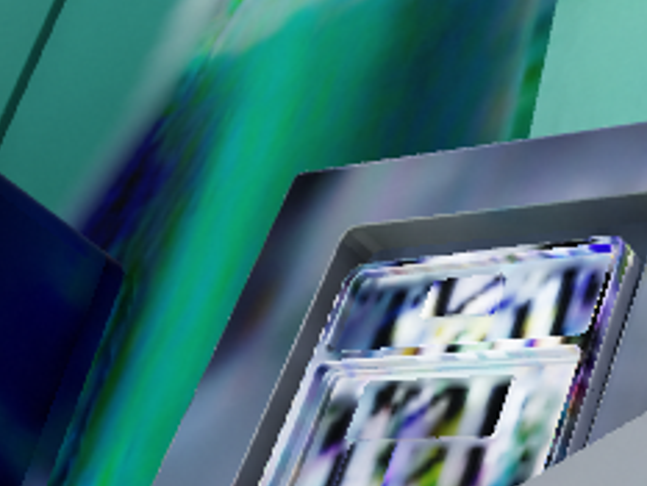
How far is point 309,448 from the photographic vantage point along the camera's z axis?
1.137 feet

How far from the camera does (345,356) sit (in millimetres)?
349

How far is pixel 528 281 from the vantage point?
328 mm

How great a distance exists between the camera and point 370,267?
361mm

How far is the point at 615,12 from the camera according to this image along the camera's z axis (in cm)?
55.2

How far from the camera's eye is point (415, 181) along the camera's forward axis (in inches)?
14.36
